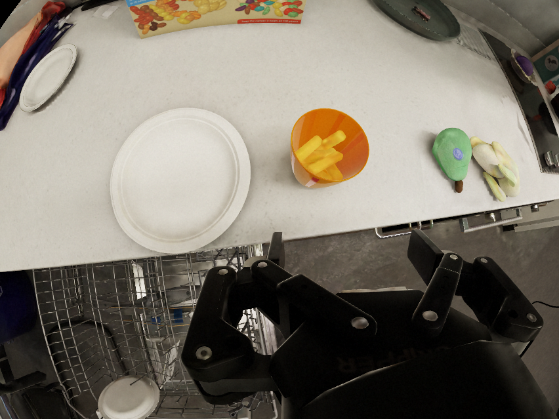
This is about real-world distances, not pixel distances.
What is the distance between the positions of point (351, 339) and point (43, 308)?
1808 mm

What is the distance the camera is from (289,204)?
29.0cm

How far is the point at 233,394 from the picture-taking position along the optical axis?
0.224ft

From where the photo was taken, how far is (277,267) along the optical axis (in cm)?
11.0

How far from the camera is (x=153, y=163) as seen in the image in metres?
0.280

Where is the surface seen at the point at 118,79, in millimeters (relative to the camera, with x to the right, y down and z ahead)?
(-259, -210, 300)

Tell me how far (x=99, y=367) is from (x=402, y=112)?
66.95 inches

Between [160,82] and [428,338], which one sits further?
[160,82]

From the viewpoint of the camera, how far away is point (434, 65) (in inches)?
14.59

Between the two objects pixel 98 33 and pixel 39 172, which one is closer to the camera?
pixel 39 172

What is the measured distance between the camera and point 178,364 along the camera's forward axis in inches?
32.10

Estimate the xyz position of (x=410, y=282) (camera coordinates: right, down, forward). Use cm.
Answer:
(71.7, 39.5, 118.3)

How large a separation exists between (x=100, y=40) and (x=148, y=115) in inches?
10.21

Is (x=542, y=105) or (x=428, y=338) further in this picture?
(x=542, y=105)

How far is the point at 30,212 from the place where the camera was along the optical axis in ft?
0.820

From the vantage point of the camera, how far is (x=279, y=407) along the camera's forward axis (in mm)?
998

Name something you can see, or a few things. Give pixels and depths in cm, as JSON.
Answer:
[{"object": "white plate", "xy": [64, 73], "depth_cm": 29.3}, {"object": "orange cup", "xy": [308, 124], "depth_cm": 24.9}, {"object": "light grey slab", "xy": [545, 222], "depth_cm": 92.2}]

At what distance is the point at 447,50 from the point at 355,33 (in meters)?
0.249
